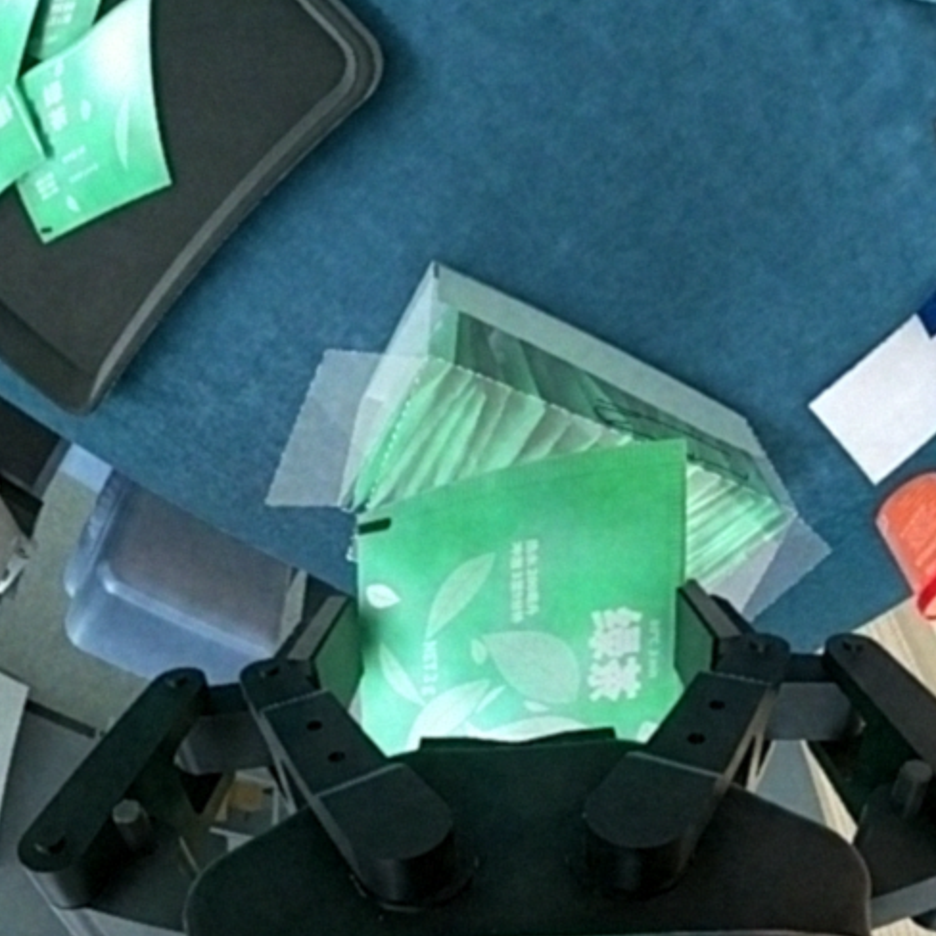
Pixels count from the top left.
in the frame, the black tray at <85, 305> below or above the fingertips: above
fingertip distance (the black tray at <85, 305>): 31 centimeters
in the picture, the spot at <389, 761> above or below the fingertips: below
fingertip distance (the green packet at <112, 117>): 28 centimeters
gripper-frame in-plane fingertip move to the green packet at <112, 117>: 19 centimeters left, 20 centimeters up
